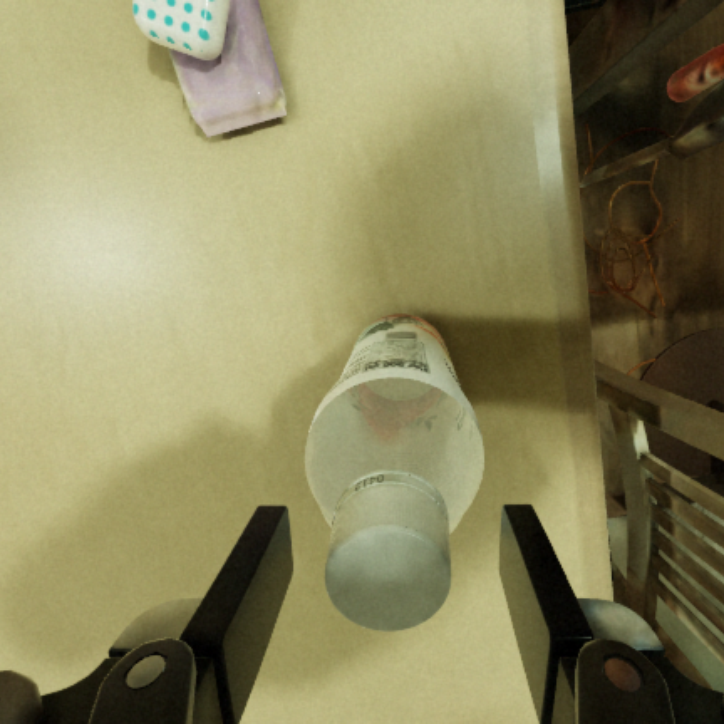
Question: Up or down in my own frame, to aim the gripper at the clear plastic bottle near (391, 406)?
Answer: Up

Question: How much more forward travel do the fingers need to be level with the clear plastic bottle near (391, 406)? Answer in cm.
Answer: 2.7 centimetres

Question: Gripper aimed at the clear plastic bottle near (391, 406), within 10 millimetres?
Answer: No

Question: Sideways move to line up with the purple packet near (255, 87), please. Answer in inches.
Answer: Left by 3.3 inches

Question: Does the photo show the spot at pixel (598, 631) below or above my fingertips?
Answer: Below

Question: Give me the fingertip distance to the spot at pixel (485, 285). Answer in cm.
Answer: 20.7 centimetres

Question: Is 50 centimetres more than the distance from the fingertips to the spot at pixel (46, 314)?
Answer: Yes

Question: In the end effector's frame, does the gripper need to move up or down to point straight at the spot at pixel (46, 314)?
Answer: Up

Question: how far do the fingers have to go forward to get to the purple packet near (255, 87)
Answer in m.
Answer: 0.175 metres

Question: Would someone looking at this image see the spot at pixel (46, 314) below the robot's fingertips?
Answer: No

